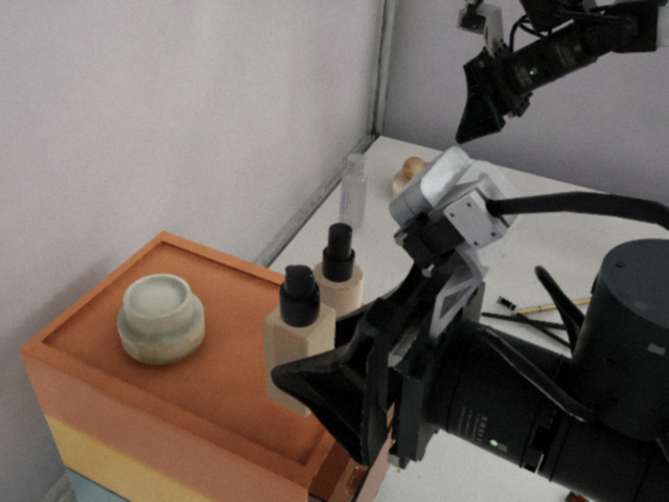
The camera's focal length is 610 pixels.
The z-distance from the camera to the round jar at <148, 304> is 430 millimetres.
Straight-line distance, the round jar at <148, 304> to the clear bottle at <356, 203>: 514 millimetres.
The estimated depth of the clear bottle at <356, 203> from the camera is 906 millimetres.
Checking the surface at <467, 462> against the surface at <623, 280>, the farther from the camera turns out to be the surface at <467, 462>.
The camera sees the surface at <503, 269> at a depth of 886 millimetres.
